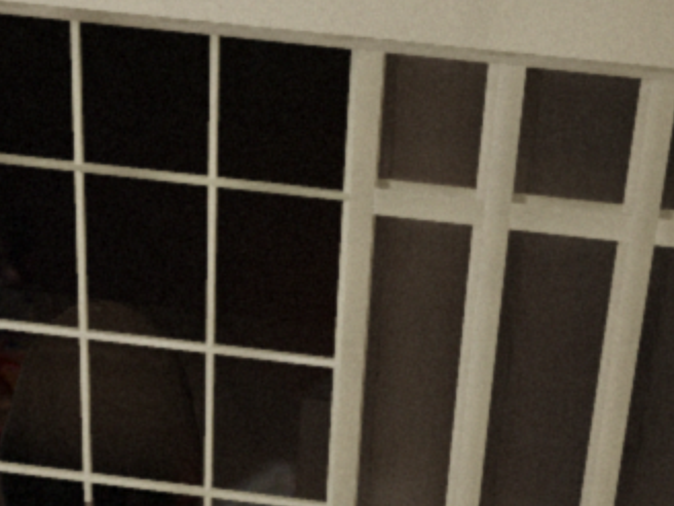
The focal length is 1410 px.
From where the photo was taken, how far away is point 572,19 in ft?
4.939

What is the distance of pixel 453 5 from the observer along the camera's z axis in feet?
4.993

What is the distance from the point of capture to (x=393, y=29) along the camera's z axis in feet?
5.059

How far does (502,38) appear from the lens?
5.003 feet
